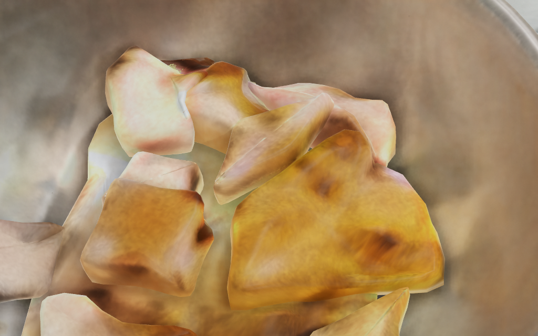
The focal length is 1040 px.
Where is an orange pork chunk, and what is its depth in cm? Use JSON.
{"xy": [142, 223], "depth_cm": 36.8}
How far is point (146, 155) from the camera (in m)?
0.392
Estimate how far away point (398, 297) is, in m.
0.362
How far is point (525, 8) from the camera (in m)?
0.457
